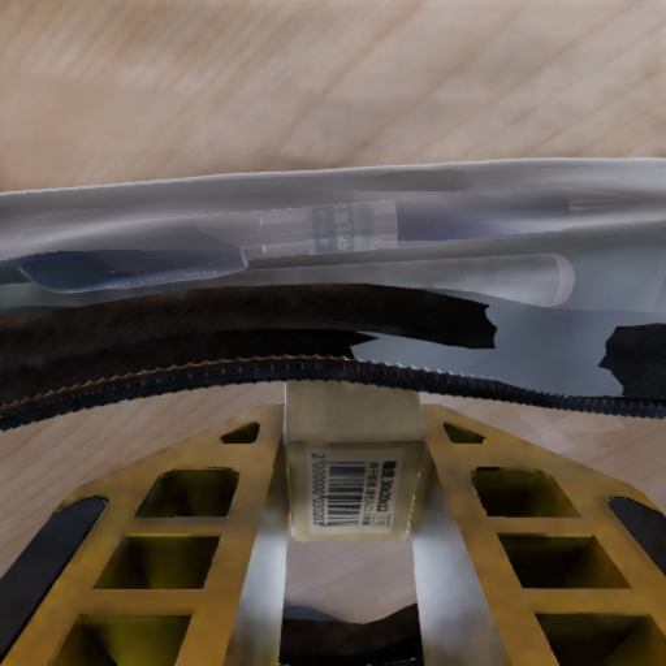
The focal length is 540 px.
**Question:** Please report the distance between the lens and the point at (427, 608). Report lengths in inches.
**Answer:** 3.2 inches from the camera.

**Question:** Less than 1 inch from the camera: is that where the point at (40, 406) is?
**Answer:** no

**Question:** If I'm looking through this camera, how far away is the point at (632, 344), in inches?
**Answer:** Roughly 2.7 inches from the viewpoint.

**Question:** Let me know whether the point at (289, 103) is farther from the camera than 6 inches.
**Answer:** no

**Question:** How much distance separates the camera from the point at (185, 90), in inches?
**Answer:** That's 4.4 inches.

